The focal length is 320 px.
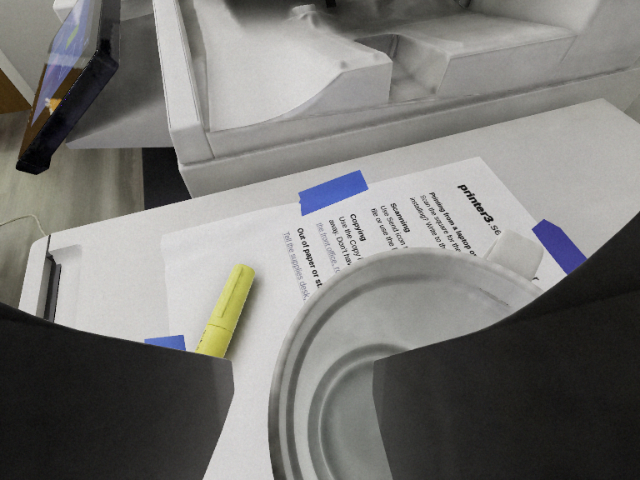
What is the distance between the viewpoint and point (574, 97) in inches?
13.80

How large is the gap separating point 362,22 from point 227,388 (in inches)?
16.69

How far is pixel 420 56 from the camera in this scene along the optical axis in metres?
0.298

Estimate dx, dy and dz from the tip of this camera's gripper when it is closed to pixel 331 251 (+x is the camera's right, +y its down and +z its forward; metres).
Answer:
(0.013, -0.032, 0.139)

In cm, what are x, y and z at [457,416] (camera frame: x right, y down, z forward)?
(1.8, 2.3, 4.1)

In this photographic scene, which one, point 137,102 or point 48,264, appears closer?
point 48,264

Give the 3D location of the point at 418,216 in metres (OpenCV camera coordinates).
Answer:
(0.078, -0.019, 0.252)

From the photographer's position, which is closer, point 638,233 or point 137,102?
point 638,233

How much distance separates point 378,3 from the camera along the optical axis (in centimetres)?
39.5

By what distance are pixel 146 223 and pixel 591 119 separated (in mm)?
427

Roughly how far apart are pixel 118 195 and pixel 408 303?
181.1 centimetres

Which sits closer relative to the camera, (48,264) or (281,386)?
(281,386)

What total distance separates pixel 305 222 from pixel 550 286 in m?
0.178

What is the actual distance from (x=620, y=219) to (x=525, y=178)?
0.073 metres

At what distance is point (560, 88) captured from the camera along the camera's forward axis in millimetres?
332

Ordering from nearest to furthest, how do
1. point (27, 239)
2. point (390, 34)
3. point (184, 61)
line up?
point (184, 61) → point (390, 34) → point (27, 239)

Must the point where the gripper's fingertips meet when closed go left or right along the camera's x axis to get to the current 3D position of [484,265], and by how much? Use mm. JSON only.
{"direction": "right", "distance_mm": 55}

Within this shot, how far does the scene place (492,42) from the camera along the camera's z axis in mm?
276

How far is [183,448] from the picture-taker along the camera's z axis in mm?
63

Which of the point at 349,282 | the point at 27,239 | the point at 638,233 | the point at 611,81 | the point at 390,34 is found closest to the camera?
the point at 638,233

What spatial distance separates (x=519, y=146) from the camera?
297 millimetres

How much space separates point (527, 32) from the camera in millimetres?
292

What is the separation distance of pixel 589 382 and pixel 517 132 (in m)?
0.353

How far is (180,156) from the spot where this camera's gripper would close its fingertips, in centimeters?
22.0

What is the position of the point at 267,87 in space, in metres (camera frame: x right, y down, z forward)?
(-0.046, -0.134, 0.280)

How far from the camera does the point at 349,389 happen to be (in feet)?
0.550

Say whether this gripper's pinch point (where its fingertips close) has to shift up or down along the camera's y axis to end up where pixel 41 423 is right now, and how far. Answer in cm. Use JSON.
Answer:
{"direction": "up", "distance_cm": 2.2}
